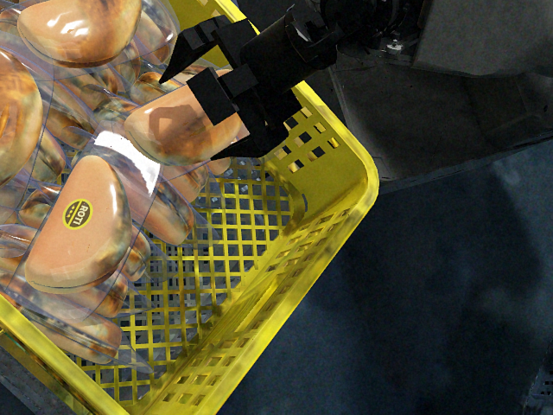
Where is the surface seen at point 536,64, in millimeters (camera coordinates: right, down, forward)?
(233, -128, 583)

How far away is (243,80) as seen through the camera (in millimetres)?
550

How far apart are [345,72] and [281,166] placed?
0.757 feet

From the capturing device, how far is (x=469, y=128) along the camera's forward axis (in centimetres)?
112.2

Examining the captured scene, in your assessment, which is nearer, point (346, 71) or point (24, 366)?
point (24, 366)

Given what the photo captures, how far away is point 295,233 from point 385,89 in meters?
0.335

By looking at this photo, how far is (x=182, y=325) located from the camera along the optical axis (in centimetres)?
77.6

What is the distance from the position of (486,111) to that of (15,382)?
2.748 ft

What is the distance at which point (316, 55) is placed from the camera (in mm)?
545

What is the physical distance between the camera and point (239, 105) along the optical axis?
1.961ft

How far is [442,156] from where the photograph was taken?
42.40 inches

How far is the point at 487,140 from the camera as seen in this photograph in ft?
3.710

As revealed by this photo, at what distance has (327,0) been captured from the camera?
52.9cm

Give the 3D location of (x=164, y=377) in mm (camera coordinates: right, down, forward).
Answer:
(-129, 196, 751)

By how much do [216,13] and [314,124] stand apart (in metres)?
0.175

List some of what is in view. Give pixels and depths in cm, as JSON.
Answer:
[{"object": "yellow plastic crate", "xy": [251, 309], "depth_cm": 75.0}, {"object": "bagged bun", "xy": [102, 209], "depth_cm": 62.5}]

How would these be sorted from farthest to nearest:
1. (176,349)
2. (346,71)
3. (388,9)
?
(346,71) → (176,349) → (388,9)
